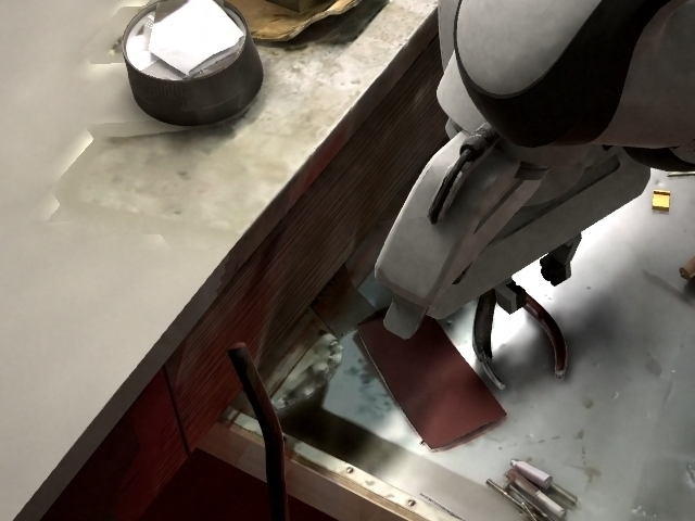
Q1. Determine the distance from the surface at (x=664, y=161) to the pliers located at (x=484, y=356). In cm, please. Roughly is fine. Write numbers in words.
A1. twenty-six centimetres

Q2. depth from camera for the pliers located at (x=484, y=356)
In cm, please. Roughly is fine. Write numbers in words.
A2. one hundred twenty-five centimetres

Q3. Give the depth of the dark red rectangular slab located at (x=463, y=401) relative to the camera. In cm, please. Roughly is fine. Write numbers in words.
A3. one hundred twenty-three centimetres

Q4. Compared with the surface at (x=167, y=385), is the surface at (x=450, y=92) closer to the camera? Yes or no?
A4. yes

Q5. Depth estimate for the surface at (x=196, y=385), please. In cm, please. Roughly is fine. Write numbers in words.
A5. one hundred eleven centimetres

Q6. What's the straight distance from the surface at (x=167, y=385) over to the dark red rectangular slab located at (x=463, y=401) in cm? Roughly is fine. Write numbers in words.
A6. twenty-five centimetres

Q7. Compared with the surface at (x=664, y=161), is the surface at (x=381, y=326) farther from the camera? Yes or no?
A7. yes

